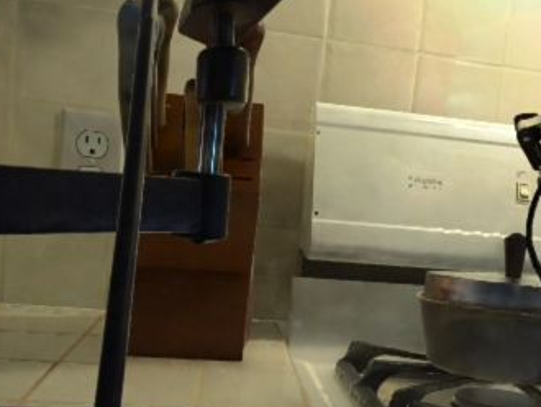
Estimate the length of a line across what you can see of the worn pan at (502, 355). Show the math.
Physical span ≈ 5.6 cm
Opposite edges: (496, 380), (506, 312)
Apparent span = √((506 - 496)² + (380 - 312)²) = 69 px
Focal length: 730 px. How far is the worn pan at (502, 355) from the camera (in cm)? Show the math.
Depth = focal length · physical span / apparent span = 730 · 5.6 / 69 = 59.2 cm
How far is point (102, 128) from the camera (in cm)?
80.7
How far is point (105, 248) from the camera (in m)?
0.826
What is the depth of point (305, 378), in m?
0.647
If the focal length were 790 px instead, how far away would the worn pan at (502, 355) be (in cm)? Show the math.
Depth = focal length · physical span / apparent span = 790 · 5.6 / 69 = 64.1 cm
